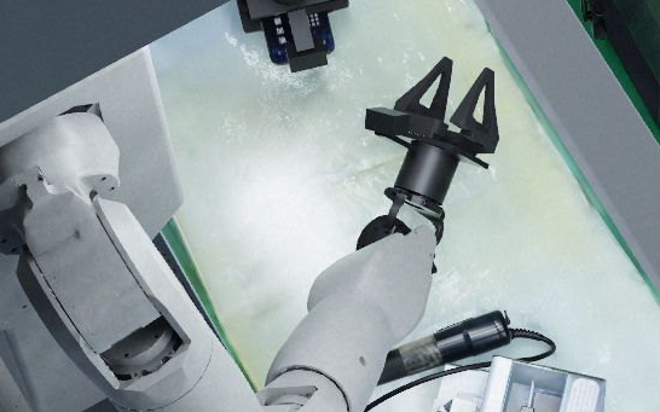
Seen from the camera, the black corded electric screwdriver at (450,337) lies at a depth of 4.16 m.
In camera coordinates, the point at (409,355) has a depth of 4.15 m.
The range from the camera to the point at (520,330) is 4.17 m.
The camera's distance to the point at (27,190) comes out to 3.37 m.
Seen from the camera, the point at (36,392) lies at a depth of 4.00 m.
